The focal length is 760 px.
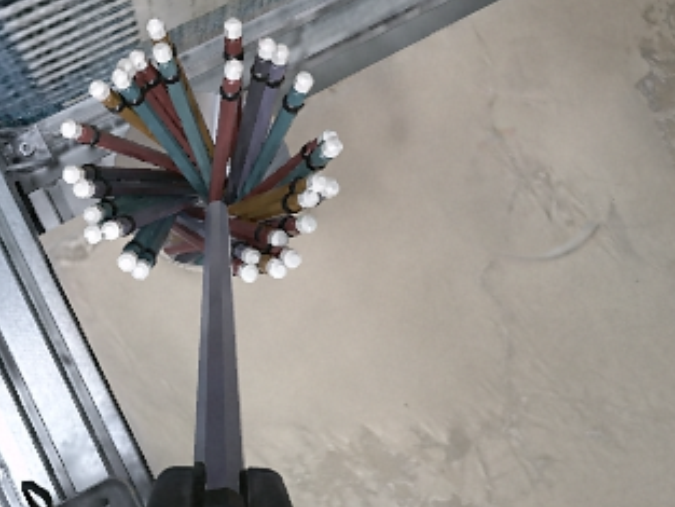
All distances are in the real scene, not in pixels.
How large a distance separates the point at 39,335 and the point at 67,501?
9.3 centimetres

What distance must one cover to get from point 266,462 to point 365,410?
64mm

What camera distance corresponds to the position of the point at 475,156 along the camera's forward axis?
1.561ft

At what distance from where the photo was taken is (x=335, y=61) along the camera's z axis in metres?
0.515

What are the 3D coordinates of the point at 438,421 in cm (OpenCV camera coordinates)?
(5.5, 9.5, 45.4)

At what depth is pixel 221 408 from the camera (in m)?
0.111

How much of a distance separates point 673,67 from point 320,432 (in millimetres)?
315

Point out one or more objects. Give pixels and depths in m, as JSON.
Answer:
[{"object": "pen", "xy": [223, 365], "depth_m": 0.124}]

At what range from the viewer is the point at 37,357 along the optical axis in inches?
16.44

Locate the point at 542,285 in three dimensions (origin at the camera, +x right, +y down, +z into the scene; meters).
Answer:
(0.118, 0.018, 0.474)

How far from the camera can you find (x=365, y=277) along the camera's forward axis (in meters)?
0.455

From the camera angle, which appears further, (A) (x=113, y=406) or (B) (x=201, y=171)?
(A) (x=113, y=406)

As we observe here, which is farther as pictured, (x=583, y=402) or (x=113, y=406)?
(x=583, y=402)

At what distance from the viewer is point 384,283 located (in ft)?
1.499

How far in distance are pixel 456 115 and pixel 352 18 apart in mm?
108

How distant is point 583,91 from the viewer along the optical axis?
19.42 inches

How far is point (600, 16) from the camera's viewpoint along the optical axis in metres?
0.502
